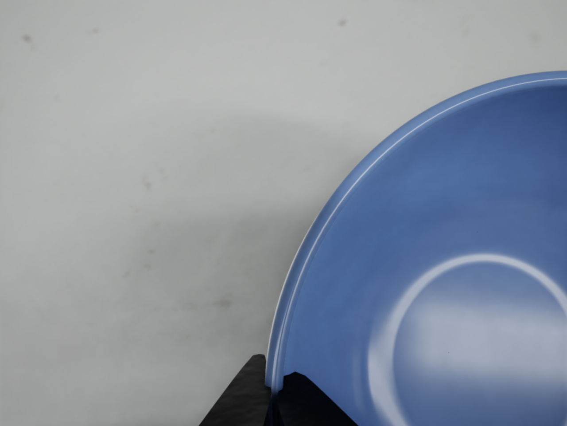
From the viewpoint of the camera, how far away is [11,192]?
0.198 meters

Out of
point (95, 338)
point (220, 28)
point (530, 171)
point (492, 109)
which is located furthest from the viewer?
point (220, 28)

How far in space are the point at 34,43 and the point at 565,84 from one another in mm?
170

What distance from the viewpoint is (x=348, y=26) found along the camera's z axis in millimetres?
225

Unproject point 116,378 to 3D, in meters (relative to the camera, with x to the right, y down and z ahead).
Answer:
(-0.054, 0.054, 0.195)

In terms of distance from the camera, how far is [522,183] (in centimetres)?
16.4

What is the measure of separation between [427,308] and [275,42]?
11.2 cm

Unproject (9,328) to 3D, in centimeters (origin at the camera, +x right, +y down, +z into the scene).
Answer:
(-8.8, 3.7, 19.2)

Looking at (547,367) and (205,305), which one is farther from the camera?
(205,305)

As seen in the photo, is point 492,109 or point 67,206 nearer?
point 492,109

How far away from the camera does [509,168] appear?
16.1cm

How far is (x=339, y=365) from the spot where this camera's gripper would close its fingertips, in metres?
0.038

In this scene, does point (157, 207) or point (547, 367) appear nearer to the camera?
point (547, 367)

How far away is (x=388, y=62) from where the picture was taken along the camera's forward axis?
8.87 inches

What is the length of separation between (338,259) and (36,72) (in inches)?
5.00

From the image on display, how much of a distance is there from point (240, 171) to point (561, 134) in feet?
0.344

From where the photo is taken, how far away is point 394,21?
228 millimetres

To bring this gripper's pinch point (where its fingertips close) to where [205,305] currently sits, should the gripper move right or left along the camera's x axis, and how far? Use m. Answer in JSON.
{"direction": "left", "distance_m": 0.024}

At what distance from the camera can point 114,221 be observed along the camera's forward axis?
0.202m

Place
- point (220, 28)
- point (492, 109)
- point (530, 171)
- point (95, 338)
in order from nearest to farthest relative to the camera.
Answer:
point (492, 109) < point (530, 171) < point (95, 338) < point (220, 28)

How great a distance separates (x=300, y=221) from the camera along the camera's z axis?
8.32 inches

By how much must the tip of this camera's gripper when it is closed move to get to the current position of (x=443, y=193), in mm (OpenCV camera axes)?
(46, -43, 38)

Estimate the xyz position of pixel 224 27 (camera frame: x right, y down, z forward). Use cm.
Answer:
(-2.2, -6.7, 21.8)

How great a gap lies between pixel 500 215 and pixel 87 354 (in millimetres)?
135

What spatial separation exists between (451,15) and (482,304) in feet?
0.395

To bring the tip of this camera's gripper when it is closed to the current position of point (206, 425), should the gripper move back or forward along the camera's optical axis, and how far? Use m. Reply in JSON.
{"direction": "back", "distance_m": 0.026}

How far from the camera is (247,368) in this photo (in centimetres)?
12.0
